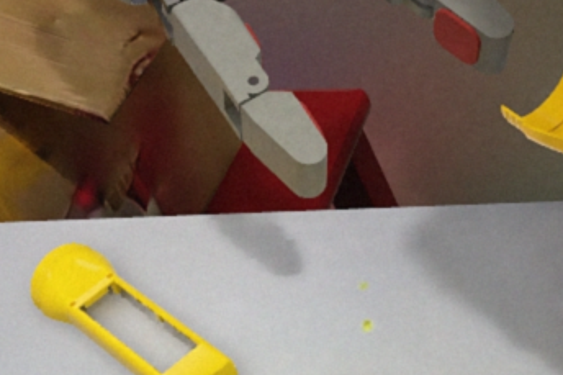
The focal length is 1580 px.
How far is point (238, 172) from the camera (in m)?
1.48
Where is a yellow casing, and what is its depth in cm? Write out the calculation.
Position in the image: (58, 282)
Endpoints: (109, 354), (153, 301)
Size in pixels = sqrt((153 - 109)**2 + (354 - 301)**2) = 69 px
Real size ~ 4.1 cm
Depth = focal length * real size / size in pixels = 1580 * 4.1 / 69 = 93.9 cm
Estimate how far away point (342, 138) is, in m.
1.48
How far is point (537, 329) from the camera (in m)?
0.85
